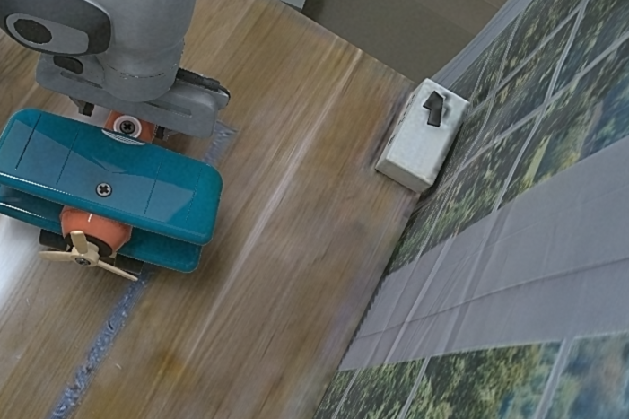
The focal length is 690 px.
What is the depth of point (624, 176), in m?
0.445
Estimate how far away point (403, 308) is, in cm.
76.9
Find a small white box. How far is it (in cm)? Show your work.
Pixel: (437, 109)
Edges: (400, 183), (447, 89)
Apparent size = sqrt((447 - 400)^2 + (183 - 89)^2) = 105 px
Physical size ≈ 14.5 cm
Depth = focal length * physical size / apparent size = 690 * 14.5 / 105 = 95.3 cm
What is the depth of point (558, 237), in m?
0.487
